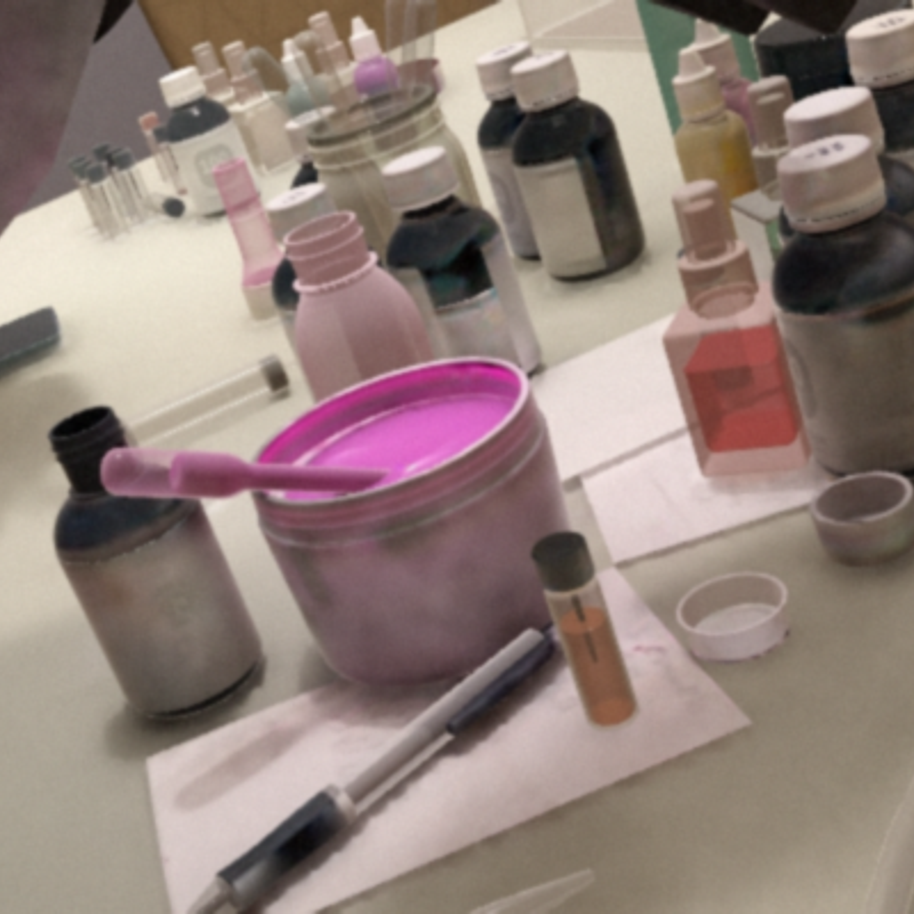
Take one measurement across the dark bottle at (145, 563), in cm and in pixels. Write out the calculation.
Real size ~ 10.3 cm
Edges: (75, 413), (211, 705)
Size in pixels = sqrt((211 - 75)**2 + (705 - 413)**2) = 322 px
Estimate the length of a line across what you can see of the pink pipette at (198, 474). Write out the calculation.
Real size ~ 8.6 cm
Edges: (100, 470), (376, 483)
Size in pixels = sqrt((376 - 100)**2 + (483 - 470)**2) = 276 px
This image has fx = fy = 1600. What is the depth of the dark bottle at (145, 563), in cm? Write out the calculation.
Depth = focal length * real size / size in pixels = 1600 * 10.3 / 322 = 51.2 cm
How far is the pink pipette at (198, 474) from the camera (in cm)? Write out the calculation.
Depth = focal length * real size / size in pixels = 1600 * 8.6 / 276 = 49.9 cm
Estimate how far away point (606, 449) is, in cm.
57.2
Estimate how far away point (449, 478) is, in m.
0.453
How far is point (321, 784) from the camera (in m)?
0.453
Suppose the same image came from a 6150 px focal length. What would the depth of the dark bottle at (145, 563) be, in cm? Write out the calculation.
Depth = focal length * real size / size in pixels = 6150 * 10.3 / 322 = 196.7 cm
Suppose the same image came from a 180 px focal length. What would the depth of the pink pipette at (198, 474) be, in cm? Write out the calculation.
Depth = focal length * real size / size in pixels = 180 * 8.6 / 276 = 5.6 cm
